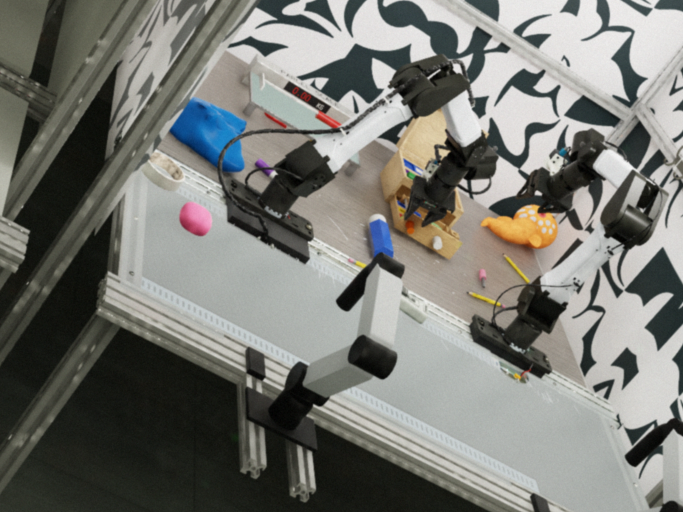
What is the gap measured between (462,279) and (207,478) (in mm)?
786

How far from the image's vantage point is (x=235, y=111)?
3.188m

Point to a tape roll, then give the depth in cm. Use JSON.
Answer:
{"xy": [162, 182], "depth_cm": 264.7}

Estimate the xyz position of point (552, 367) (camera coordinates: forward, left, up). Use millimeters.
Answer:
(3149, -463, -245)

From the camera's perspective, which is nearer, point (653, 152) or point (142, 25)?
point (142, 25)

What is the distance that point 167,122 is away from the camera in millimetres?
2474

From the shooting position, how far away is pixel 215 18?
7.656ft

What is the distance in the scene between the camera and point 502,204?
3.778 m

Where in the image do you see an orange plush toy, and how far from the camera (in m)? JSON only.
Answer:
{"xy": [528, 218], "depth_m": 3.638}

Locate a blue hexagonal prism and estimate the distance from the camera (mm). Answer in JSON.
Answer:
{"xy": [377, 236], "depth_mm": 3038}

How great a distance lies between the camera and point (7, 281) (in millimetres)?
3561

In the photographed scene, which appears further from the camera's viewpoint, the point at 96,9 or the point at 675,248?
the point at 675,248

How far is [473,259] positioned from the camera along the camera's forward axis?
132.90 inches

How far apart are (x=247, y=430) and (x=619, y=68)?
1.805 metres

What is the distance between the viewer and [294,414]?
7.344ft

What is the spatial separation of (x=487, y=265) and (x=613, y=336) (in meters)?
0.336

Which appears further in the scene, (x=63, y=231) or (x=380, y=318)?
(x=63, y=231)

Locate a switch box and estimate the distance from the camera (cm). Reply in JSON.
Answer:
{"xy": [407, 302], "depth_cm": 286.1}

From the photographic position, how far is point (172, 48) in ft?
9.016

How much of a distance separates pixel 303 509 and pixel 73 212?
131.7 cm

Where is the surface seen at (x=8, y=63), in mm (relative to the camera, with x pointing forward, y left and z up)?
(2693, 625, 362)
